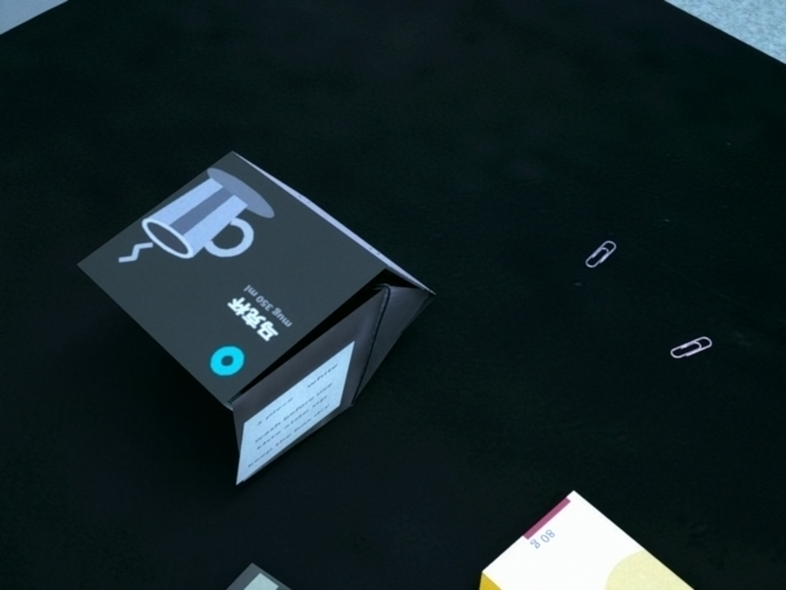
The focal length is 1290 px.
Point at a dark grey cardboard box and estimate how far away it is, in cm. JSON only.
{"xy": [215, 268], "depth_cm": 60.2}
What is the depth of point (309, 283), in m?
0.598
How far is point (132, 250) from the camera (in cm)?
60.7
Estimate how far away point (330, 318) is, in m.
0.687
